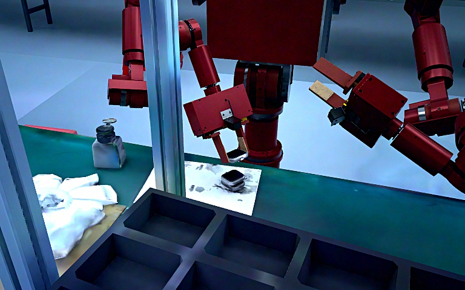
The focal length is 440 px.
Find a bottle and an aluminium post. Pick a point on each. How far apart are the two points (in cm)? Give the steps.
Bottle: pixel (106, 154), depth ≈ 108.2 cm
Aluminium post: pixel (168, 75), depth ≈ 67.3 cm
Difference in the image plane ≈ 25.0 cm
Depth difference = 108.2 - 67.3 = 40.9 cm
Total distance = √(difference in the image plane² + depth difference²) = √(25.0² + 40.9²) = 47.9 cm
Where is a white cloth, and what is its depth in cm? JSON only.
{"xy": [43, 193], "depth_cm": 92.4}
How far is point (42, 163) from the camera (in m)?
1.123
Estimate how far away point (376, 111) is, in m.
0.668
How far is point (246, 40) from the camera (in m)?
1.111
